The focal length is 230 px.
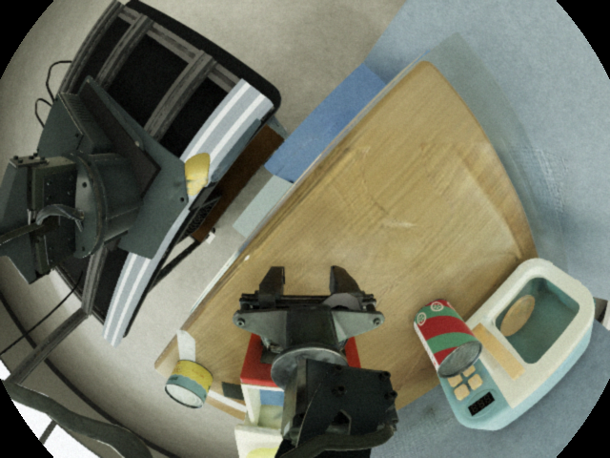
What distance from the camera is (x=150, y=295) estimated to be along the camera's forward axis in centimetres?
103.5

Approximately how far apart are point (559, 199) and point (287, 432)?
40.8 cm

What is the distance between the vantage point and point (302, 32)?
0.683 metres

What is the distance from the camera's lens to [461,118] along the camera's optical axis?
0.186 metres

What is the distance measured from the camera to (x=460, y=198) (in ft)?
0.694

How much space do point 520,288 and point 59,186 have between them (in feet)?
1.653

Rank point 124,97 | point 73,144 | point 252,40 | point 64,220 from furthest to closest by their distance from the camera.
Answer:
point 252,40, point 124,97, point 73,144, point 64,220

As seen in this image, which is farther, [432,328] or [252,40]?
[252,40]

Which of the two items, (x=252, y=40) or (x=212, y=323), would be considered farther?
(x=252, y=40)

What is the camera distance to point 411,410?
1.013ft

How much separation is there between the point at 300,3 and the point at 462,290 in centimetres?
108.8

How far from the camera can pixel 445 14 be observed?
0.445ft

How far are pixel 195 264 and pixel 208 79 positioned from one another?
910mm

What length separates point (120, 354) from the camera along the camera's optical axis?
123.0cm

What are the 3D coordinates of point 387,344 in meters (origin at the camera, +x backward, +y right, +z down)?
(-0.269, 0.108, 0.152)

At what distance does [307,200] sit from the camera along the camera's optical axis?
0.215 metres

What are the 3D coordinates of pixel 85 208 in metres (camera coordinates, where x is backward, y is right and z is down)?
(-0.135, -0.185, -0.017)
